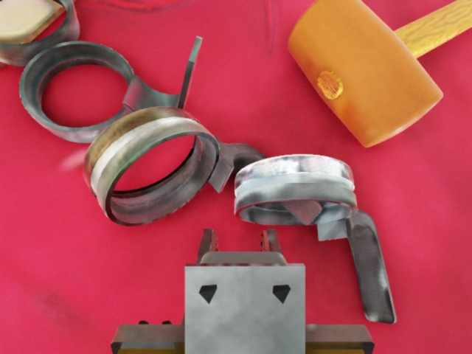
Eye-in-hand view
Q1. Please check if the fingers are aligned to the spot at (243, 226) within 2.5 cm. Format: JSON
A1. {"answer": true}

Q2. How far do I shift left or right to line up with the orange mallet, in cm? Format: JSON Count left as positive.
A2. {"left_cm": -9.5}

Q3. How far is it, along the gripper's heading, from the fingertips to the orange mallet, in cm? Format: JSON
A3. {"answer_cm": 6.1}

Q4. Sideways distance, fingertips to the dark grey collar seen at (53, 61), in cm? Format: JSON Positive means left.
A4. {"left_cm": 13.1}

